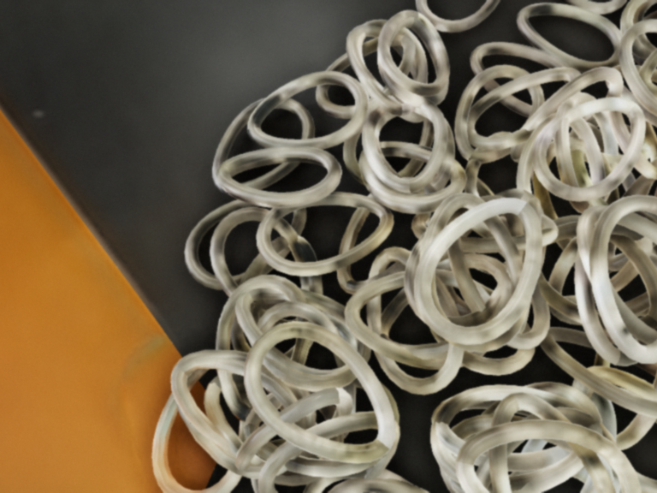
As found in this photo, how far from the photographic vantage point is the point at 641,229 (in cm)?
10.0

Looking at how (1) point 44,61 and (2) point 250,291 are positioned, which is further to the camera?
(1) point 44,61

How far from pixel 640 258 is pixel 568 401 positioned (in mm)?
30

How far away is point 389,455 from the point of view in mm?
104

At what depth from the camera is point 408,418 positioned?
11.9 centimetres

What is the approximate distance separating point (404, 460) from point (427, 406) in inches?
0.48

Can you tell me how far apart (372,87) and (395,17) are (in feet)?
0.073

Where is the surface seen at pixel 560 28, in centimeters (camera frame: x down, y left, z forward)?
(-6.0, -6.4, 15.1)

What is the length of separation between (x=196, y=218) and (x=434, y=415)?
7.0 centimetres

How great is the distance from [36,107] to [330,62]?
7.6 centimetres

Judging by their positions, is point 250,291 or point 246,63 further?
point 246,63

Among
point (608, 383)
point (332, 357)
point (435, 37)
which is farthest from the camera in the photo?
point (435, 37)

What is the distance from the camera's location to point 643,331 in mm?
93

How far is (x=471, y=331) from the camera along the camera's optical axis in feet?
0.307

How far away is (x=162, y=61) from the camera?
0.147m

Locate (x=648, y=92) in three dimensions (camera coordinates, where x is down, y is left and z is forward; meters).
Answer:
(-0.036, -0.074, 0.126)

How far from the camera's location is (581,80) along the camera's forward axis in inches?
4.77

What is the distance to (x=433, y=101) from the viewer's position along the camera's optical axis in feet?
0.439

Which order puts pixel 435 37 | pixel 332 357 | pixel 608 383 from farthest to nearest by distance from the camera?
pixel 435 37
pixel 332 357
pixel 608 383

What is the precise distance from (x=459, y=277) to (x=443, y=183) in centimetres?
2.6

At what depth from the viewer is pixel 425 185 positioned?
120 millimetres

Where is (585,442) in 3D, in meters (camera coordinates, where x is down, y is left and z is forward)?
(0.032, -0.043, 0.090)

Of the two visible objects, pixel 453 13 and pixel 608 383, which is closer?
pixel 608 383
